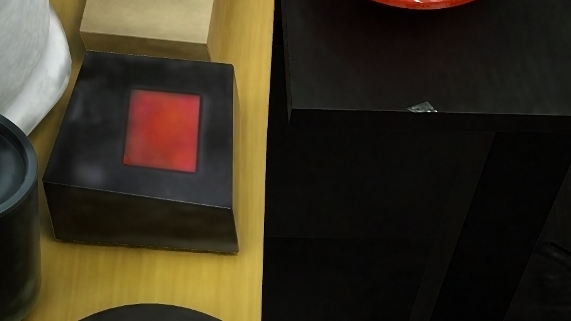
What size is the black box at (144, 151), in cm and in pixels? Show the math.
Real span ≈ 12.5 cm
Edge pixels: (138, 245), (152, 56)
Apparent span = √((152 - 138)² + (245 - 56)²) = 190 px
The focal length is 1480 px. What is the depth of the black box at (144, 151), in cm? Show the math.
Distance from the camera = focal length · real span / apparent span = 1480 · 12.5 / 190 = 97.4 cm
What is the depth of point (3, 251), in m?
0.827
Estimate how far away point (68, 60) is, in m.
0.972
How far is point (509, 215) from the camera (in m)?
1.407
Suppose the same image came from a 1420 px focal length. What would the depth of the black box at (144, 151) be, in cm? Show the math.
Distance from the camera = focal length · real span / apparent span = 1420 · 12.5 / 190 = 93.4 cm
